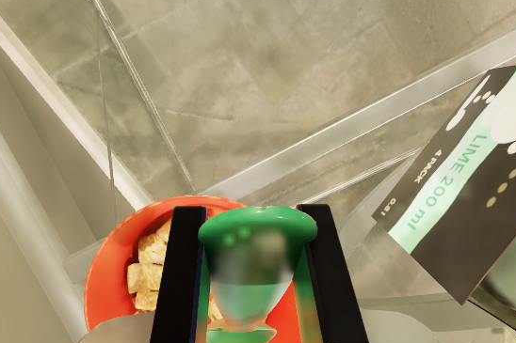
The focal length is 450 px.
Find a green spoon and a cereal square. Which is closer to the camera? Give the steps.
Green spoon: pixel (270, 243), depth ≈ 8.3 cm
Cereal square: pixel (156, 253), depth ≈ 26.6 cm
Comparison: 8.3 < 26.6
Answer: green spoon
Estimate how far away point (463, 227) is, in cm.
19.3
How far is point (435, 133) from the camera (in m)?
0.272
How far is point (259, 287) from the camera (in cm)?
10.4
